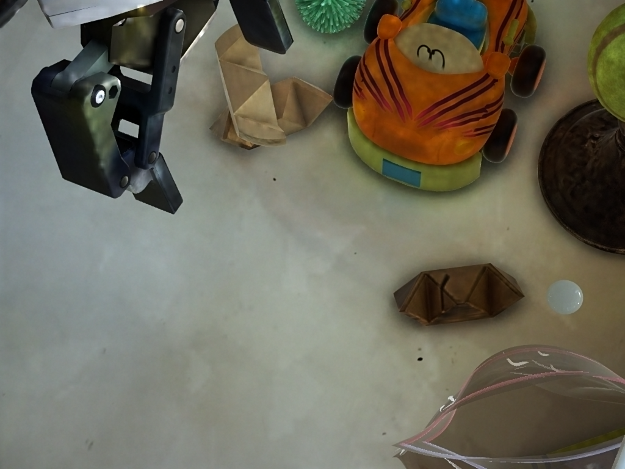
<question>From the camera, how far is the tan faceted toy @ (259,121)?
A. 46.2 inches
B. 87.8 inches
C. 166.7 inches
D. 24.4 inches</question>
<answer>A</answer>
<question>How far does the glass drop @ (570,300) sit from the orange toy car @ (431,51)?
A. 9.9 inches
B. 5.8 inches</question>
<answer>B</answer>
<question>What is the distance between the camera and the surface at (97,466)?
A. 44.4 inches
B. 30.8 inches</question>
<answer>A</answer>
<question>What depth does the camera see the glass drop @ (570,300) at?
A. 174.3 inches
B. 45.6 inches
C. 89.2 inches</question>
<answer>B</answer>
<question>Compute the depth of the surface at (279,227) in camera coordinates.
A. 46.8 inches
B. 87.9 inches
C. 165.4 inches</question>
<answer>A</answer>
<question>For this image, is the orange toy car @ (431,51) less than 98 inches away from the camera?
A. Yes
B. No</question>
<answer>A</answer>
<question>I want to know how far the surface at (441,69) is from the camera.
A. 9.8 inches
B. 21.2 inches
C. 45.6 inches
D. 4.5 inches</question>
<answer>C</answer>
